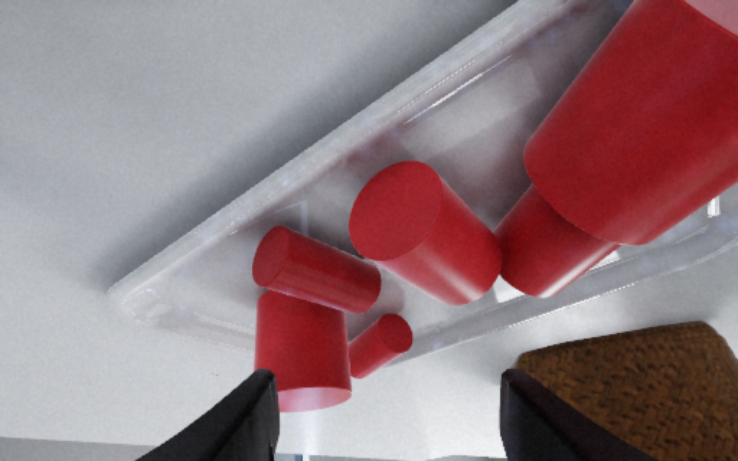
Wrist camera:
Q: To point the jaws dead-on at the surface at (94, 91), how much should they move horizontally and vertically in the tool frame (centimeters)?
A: left by 7.7 cm and up by 8.5 cm
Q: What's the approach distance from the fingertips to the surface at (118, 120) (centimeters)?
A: around 1.2 cm
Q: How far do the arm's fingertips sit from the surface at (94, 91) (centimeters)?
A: around 11.5 cm
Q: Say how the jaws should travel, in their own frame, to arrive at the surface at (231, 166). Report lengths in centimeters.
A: left by 5.1 cm, up by 6.5 cm and forward by 2.9 cm
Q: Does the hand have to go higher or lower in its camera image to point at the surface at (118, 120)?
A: up
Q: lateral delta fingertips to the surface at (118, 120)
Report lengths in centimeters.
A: left by 7.6 cm
